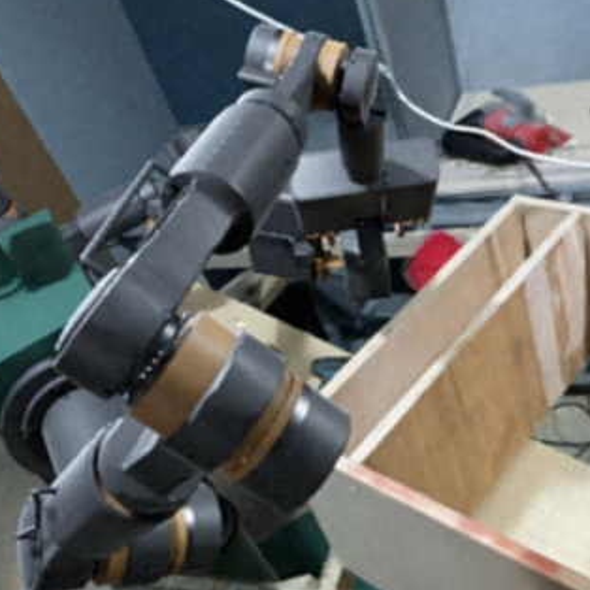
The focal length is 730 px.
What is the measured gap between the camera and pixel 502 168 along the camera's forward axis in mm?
1687

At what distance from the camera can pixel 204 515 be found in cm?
68.3

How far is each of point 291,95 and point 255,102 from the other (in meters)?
0.039

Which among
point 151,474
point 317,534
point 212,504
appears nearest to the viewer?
point 151,474

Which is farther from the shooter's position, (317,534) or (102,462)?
(317,534)

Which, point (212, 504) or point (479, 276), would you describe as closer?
point (212, 504)

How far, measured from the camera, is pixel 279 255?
971 mm

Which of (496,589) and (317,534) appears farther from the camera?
(317,534)

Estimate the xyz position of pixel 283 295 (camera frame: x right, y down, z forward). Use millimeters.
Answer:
(-29, 1, 2029)

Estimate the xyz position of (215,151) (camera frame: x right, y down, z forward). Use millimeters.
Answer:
(-46, -84, 446)

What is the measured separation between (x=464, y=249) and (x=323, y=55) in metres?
0.532

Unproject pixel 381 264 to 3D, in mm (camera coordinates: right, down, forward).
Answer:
(104, -36, 872)

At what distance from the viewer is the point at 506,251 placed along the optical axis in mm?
1096

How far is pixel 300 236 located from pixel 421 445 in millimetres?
301

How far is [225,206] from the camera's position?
435 mm

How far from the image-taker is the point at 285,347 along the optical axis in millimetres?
1447

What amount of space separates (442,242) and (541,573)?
0.965 meters

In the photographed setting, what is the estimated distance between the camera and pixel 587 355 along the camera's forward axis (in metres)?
1.158

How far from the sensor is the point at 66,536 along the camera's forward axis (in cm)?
52.0

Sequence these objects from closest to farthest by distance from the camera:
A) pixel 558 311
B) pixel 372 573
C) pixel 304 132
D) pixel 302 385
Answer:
pixel 302 385, pixel 304 132, pixel 372 573, pixel 558 311

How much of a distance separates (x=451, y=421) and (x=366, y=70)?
49.2cm

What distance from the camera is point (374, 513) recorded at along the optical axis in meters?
0.795

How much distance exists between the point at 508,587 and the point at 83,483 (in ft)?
1.418
